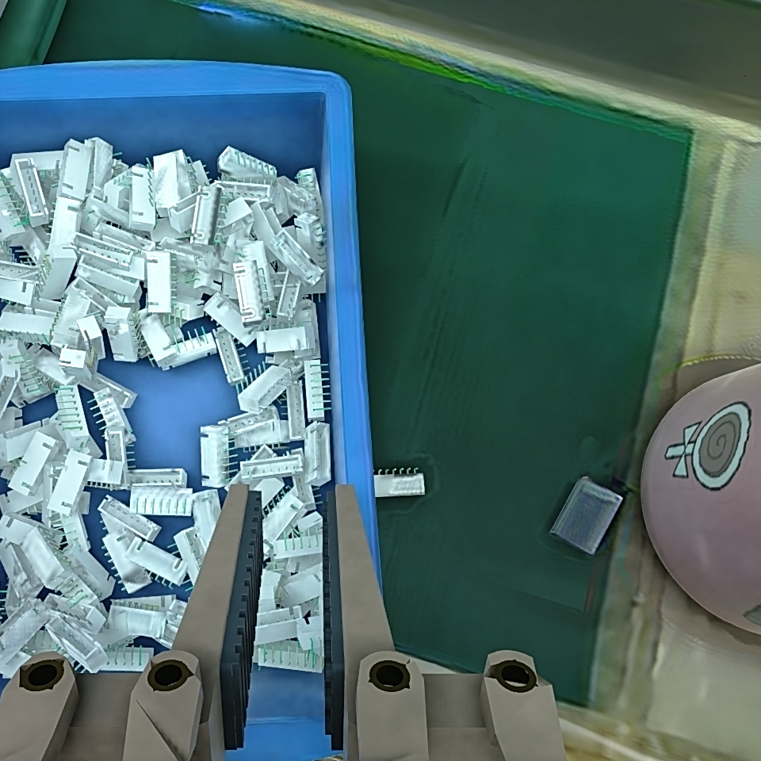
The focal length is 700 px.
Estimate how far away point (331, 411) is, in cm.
24.7
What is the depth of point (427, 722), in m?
0.10
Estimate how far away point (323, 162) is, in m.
0.24
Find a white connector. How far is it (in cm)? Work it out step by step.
Position in the image: (252, 315)
Endpoints: (247, 261), (258, 326)
Size in the image = √((258 − 247)² + (326 − 261)²) = 66 px
Real size ≈ 2.1 cm
Distance = focal length × real size / size in the image = 700 × 2.1 / 66 = 22.3 cm
